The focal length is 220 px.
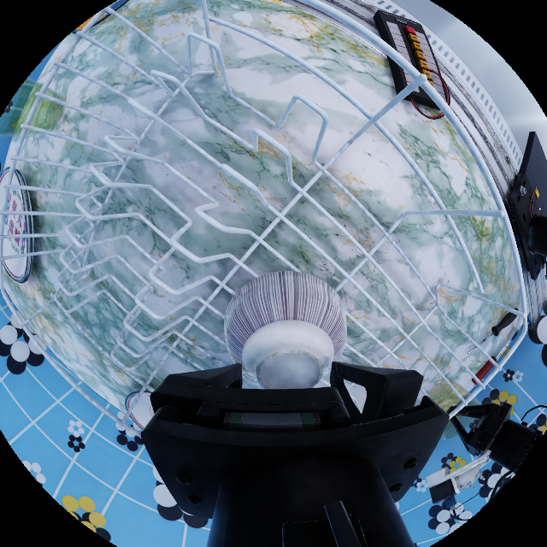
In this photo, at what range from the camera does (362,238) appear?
196 mm

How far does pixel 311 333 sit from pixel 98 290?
264 millimetres

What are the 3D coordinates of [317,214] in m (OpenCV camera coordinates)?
(0.040, -0.054, 0.189)

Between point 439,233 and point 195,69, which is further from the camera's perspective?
point 439,233

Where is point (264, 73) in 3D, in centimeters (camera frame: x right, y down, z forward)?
(-0.9, -19.1, 14.4)

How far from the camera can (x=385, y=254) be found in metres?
0.200

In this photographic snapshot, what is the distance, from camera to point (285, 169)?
177 millimetres

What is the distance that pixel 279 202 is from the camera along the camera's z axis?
186 millimetres

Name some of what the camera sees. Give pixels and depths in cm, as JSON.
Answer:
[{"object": "white wire dish rack", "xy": [479, 158], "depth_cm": 6.3}]

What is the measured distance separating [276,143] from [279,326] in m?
0.111

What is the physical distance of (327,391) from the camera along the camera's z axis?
6.8cm

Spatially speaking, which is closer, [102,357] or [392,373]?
[392,373]

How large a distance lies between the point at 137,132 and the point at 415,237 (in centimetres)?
31.3

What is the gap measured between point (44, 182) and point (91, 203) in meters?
0.130

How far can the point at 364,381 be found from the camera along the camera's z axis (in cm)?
9.2

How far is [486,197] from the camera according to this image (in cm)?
17.2

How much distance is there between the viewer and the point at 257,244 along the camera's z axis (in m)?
0.172

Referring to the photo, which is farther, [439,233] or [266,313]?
[439,233]
